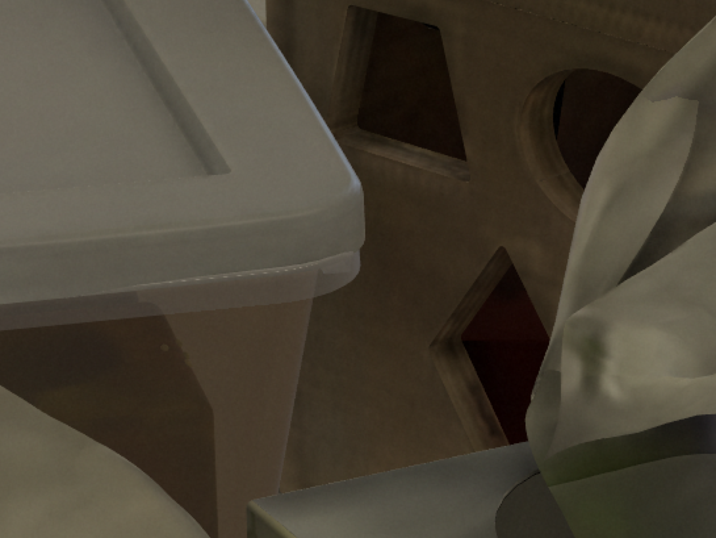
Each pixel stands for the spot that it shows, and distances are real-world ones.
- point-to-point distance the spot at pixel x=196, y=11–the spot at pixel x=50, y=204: 11.6 cm
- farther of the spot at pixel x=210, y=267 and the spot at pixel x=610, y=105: The spot at pixel x=610, y=105
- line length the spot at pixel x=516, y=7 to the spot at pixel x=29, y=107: 9.9 cm
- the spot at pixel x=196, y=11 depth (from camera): 93.0 cm
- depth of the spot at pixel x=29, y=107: 89.3 cm
